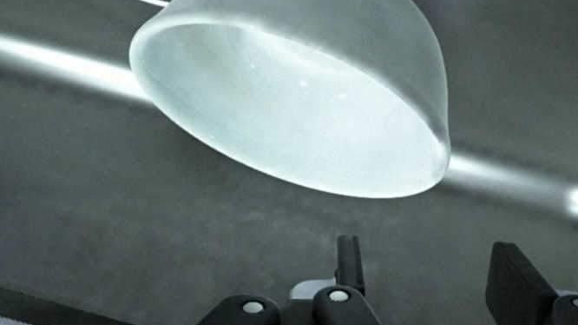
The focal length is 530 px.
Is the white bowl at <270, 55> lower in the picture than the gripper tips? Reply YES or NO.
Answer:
NO.
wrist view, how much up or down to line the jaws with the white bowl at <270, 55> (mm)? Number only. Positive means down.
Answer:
-58
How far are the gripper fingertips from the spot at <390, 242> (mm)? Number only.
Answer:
110
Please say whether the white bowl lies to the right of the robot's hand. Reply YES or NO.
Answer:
NO.
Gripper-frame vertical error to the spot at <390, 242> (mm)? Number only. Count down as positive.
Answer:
38
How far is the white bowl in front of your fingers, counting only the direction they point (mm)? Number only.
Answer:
90
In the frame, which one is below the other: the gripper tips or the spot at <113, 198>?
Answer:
The gripper tips.
